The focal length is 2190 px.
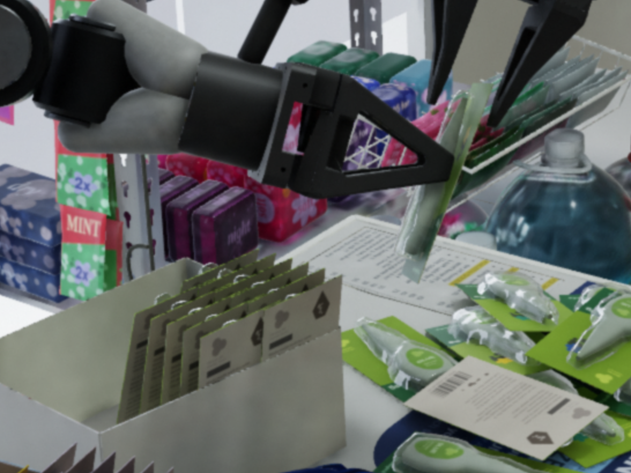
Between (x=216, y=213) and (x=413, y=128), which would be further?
(x=216, y=213)

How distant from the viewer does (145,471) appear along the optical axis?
1.081 metres

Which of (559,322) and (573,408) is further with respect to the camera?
(559,322)

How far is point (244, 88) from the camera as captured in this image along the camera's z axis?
1154mm

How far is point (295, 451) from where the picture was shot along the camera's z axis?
4.201 feet

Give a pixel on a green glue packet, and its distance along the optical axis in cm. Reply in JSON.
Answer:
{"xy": [453, 138], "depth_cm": 118.4}

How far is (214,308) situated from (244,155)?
0.113 metres

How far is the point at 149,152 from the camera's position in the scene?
117.5 centimetres

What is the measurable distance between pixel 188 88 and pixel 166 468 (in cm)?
21.4

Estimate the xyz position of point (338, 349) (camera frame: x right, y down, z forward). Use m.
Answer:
(0.013, 0.066, 1.281)

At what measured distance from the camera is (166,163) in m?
2.950

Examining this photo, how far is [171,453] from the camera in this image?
3.968ft

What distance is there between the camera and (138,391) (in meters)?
1.281

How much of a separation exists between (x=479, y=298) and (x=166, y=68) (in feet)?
1.195

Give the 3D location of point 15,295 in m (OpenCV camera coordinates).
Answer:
(-0.386, 0.076, 2.812)

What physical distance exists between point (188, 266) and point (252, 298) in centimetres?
12.5

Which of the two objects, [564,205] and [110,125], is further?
[564,205]

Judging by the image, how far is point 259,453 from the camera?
125.9cm
